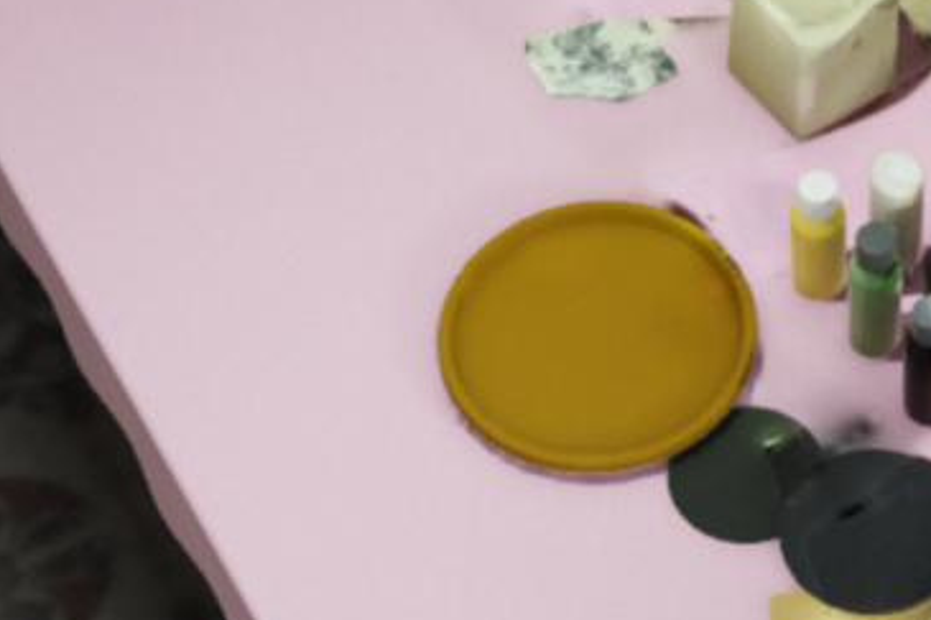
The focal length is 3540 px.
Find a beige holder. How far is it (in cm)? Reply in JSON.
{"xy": [802, 42], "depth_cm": 216.5}
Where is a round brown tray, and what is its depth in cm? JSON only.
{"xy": [557, 361], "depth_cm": 218.1}
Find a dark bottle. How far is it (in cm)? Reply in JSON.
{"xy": [929, 383], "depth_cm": 209.5}
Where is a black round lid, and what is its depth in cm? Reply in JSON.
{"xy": [863, 557], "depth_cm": 209.8}
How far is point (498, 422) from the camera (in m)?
2.164
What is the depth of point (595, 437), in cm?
215.1
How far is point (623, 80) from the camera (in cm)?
228.0
